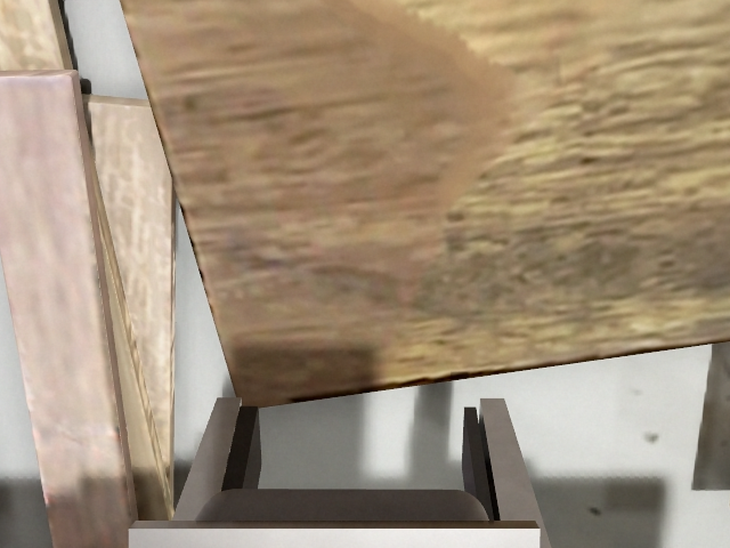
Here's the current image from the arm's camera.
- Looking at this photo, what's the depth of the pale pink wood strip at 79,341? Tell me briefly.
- Approximately 8.4 inches.
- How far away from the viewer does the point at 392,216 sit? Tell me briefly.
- 7.7 inches, roughly.
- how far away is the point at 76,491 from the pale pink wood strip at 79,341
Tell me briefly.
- About 1.5 inches apart.
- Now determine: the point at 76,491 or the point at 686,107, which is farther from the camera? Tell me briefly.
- That's the point at 76,491.
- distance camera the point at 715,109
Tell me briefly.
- 7.3 inches or so.
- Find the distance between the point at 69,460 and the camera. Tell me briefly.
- Somewhere near 8.9 inches.
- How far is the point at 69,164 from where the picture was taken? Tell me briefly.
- Maybe 7.7 inches.
